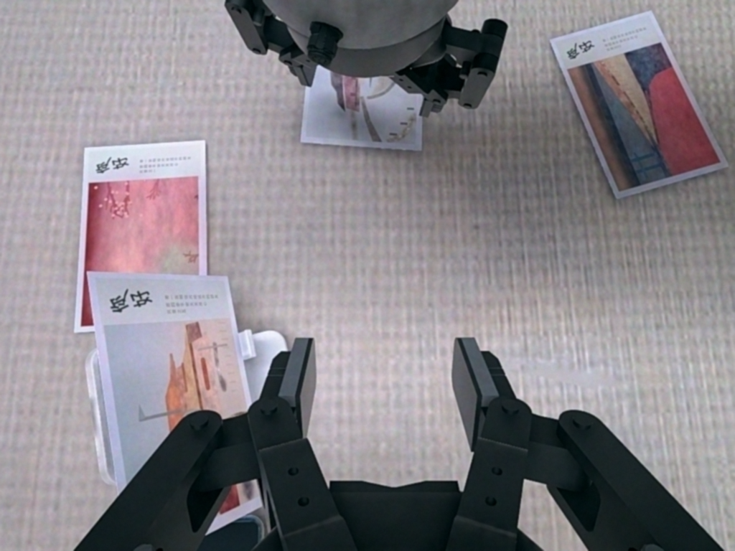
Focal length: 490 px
Question: Answer this for the image: the white phone stand at (98,411) closer to the camera than the postcard at (619,92)?
Answer: Yes

Question: Tell me the distance from the viewpoint to the surface at (64,317). (in centimeters) No need to be exact.
Answer: ~34 centimeters

Question: please estimate depth for the surface at (697,241)
(in centimeters) No need to be exact.
Answer: ~36 centimeters

Question: Depth of the surface at (219,116) from the viewer in centimeters? No need to be exact.
Answer: ~37 centimeters

Question: Would you say the surface at (671,298) sits under 50 centimeters away from the camera?
Answer: Yes

Question: Where along the depth axis is the surface at (325,362), counting from the camera in centimeters? No need to be exact.
Answer: ~34 centimeters

Question: What's the depth of the surface at (438,16) in this frame in centimeters? No need to be exact.
Answer: ~17 centimeters

Question: Compute the depth of the surface at (193,230) in camera coordinates. (in centimeters) No need to be exact.
Answer: ~35 centimeters

